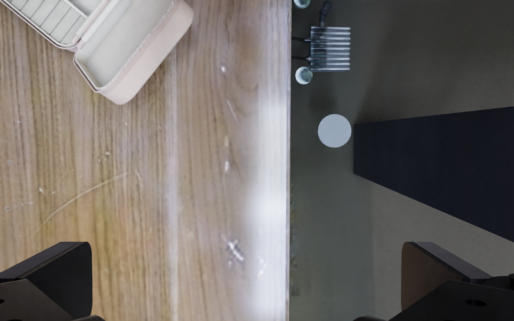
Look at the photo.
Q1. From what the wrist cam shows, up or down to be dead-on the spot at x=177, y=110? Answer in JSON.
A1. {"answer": "up"}

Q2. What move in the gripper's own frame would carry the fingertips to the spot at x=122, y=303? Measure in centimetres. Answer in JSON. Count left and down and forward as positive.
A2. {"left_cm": 12.9, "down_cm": 12.1, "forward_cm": 31.4}

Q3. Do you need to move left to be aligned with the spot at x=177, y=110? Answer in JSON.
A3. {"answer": true}

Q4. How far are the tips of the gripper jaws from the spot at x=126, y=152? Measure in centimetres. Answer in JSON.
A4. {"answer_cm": 33.6}

